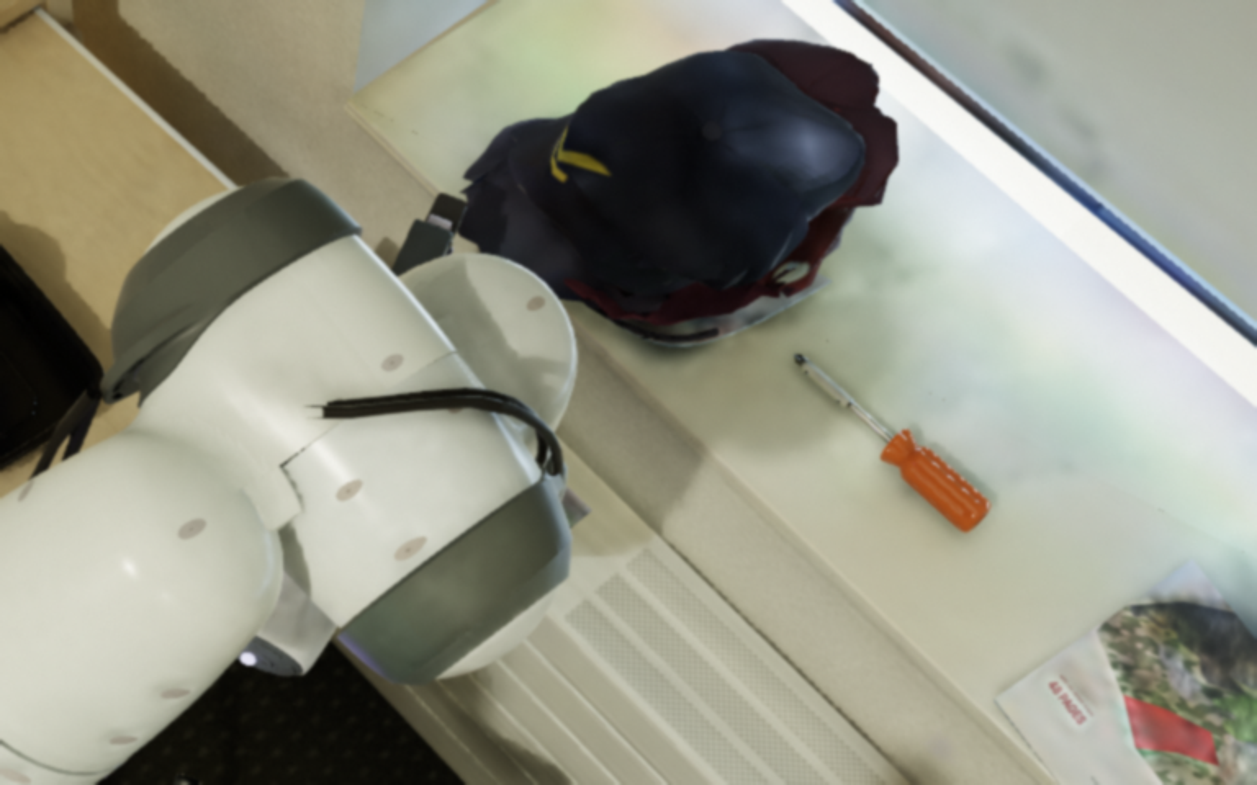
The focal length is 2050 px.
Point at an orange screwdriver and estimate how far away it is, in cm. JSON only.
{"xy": [945, 499], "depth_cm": 148.1}
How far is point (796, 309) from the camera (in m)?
1.57
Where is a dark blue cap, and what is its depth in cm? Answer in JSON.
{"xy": [742, 177], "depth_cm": 142.0}
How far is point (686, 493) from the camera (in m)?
1.57
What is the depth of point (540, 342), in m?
0.90
